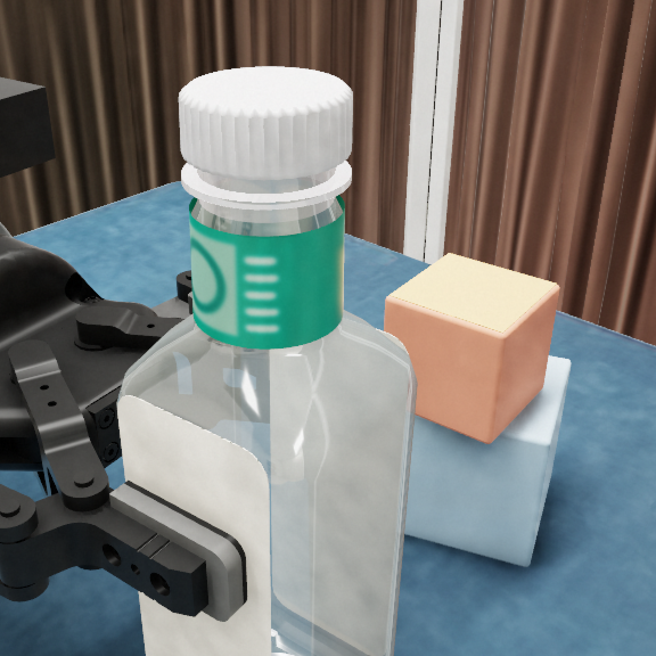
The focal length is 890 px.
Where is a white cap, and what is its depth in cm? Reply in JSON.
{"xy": [244, 107], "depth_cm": 17.1}
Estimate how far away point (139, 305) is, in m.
0.30
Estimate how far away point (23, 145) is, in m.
0.30
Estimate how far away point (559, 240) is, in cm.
85.8
